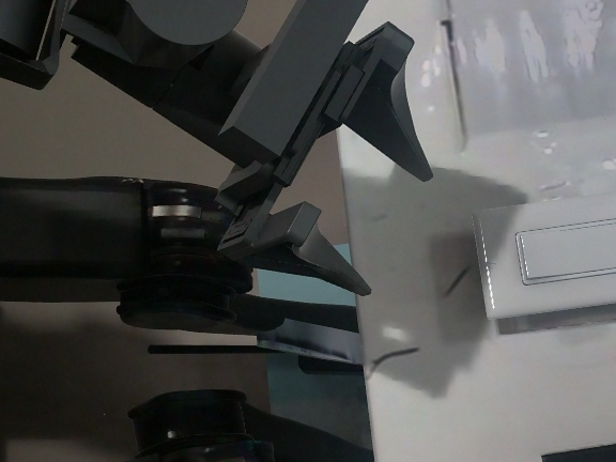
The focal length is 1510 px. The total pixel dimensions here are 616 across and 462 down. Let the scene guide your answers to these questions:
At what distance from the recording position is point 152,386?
1.703 metres

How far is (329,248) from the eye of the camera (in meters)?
0.776

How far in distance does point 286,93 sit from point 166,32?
5.9 centimetres

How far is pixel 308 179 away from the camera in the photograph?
1.741m

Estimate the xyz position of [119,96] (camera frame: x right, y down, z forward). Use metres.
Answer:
(-0.224, -0.159, 1.792)

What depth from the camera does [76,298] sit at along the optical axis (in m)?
1.260

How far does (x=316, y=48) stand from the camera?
2.235 feet

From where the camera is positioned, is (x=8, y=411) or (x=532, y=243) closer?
(x=532, y=243)

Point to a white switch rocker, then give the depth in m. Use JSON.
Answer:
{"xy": [595, 241], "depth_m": 0.889}

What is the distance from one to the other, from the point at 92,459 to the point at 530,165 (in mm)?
896

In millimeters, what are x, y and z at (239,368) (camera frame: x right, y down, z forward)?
(-78, 155, 1696)

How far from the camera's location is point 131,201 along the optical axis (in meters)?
1.176

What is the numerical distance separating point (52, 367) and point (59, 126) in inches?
11.33

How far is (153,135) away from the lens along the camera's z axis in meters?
1.776

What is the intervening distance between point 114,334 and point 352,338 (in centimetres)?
38.1

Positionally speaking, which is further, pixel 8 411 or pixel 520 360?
pixel 8 411

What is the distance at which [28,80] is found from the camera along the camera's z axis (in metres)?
0.740

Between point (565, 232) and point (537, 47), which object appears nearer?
point (565, 232)
